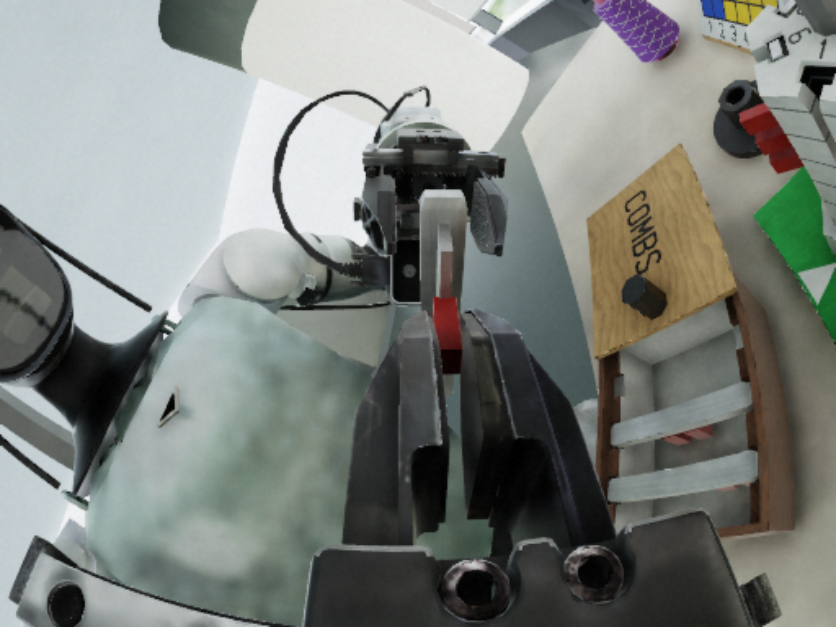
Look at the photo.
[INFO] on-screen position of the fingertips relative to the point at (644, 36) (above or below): Below.
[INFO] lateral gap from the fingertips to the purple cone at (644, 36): Right 22 centimeters.
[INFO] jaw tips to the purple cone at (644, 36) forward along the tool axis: 30 centimeters.
